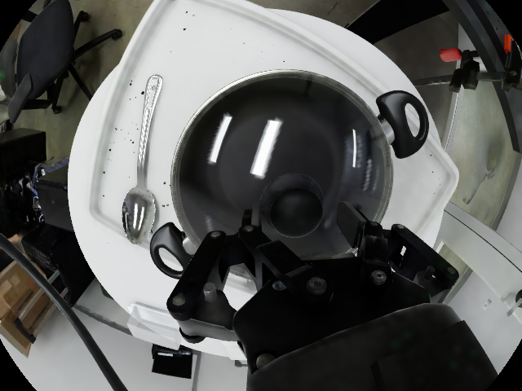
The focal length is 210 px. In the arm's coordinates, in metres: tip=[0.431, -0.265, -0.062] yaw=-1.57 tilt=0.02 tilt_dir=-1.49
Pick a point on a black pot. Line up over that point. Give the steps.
Black pot: pixel (395, 116)
Where the gripper would land: (294, 199)
Gap right in the picture ~ 0.117 m
Gap up in the picture ~ 0.086 m
Picture right, in the arm's axes = (cos(yaw), sin(yaw)) = (cos(-1.57), sin(-1.57)) = (0.001, -1.000)
Picture up, in the arm's axes = (-sin(yaw), cos(yaw)) = (1.000, 0.001)
Move = gap right * picture right + gap up * picture up = 0.117 * (0.001, -1.000) + 0.086 * (1.000, 0.001) = (0.086, -0.117) m
New position = tip + move = (0.431, -0.265) + (0.086, -0.117) = (0.517, -0.382) m
Length of the move = sqrt(0.086**2 + (-0.117)**2) = 0.145 m
Already lined up (within 0.02 m)? 0.145 >= 0.02, so no
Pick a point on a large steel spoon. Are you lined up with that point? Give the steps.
Large steel spoon: pixel (134, 205)
Where the gripper would land: (294, 199)
Gap right in the picture ~ -0.252 m
Gap up in the picture ~ -0.058 m
Picture right, in the arm's axes = (cos(yaw), sin(yaw)) = (cos(-1.57), sin(-1.57)) = (0.001, -1.000)
Picture up, in the arm's axes = (-sin(yaw), cos(yaw)) = (1.000, 0.001)
Move = gap right * picture right + gap up * picture up = -0.252 * (0.001, -1.000) + (-0.058) * (1.000, 0.001) = (-0.058, 0.252) m
New position = tip + move = (0.431, -0.265) + (-0.058, 0.252) = (0.373, -0.013) m
Length of the move = sqrt((-0.058)**2 + 0.252**2) = 0.259 m
Lined up (within 0.02 m)? 0.259 >= 0.02, so no
